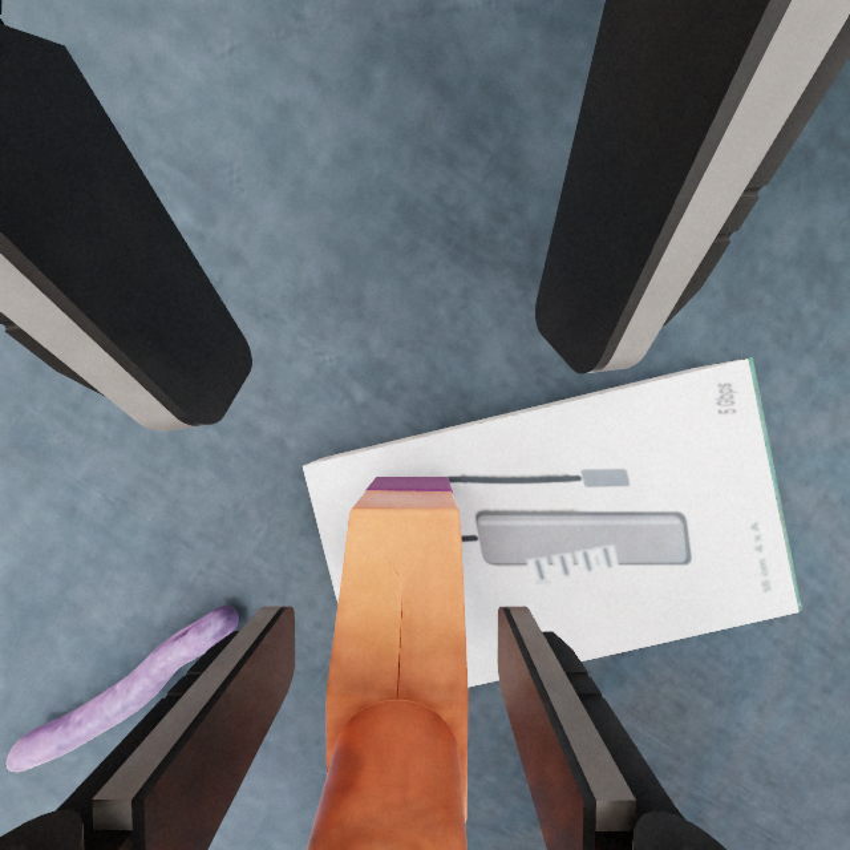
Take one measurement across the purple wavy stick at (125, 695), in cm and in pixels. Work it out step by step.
Real size ≈ 1.6 cm
Opposite edges: (117, 682), (136, 711)
Size in the image = √((136 - 117)² + (711 - 682)²) = 35 px
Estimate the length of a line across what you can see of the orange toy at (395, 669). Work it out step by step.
Real size ≈ 3.1 cm
Opposite edges: (329, 669), (467, 671)
Size in the image = √((467 - 329)² + (671 - 669)²) = 138 px
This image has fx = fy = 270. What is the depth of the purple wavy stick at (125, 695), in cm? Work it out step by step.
Distance = focal length × real size / size in the image = 270 × 1.6 / 35 = 12.3 cm
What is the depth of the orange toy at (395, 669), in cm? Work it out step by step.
Distance = focal length × real size / size in the image = 270 × 3.1 / 138 = 6.1 cm
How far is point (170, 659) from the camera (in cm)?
12.3
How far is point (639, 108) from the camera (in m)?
0.027
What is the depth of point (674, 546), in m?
0.113
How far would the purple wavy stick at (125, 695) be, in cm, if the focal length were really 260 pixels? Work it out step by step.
Distance = focal length × real size / size in the image = 260 × 1.6 / 35 = 11.9 cm
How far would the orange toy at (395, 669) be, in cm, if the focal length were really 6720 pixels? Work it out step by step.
Distance = focal length × real size / size in the image = 6720 × 3.1 / 138 = 151.0 cm
